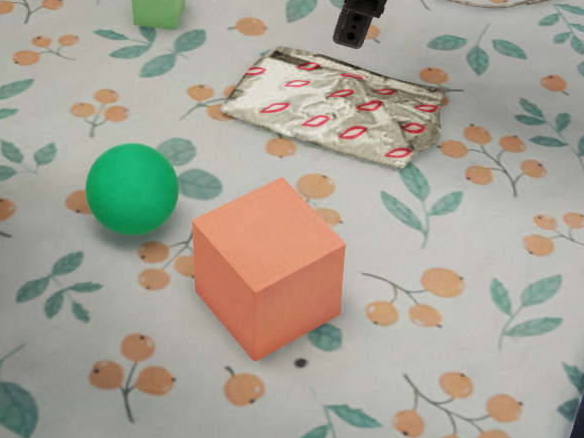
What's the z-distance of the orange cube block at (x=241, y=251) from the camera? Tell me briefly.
Somewhere near 636mm.
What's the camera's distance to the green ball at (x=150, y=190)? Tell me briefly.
The camera is 695mm from the green ball at (x=150, y=190).
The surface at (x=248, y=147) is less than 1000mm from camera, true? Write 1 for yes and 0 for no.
1
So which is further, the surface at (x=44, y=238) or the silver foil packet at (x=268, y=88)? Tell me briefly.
The silver foil packet at (x=268, y=88), it's more distant.
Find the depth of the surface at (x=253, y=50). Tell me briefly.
The camera is 886mm from the surface at (x=253, y=50).
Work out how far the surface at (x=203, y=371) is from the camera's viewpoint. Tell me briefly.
656mm, roughly.
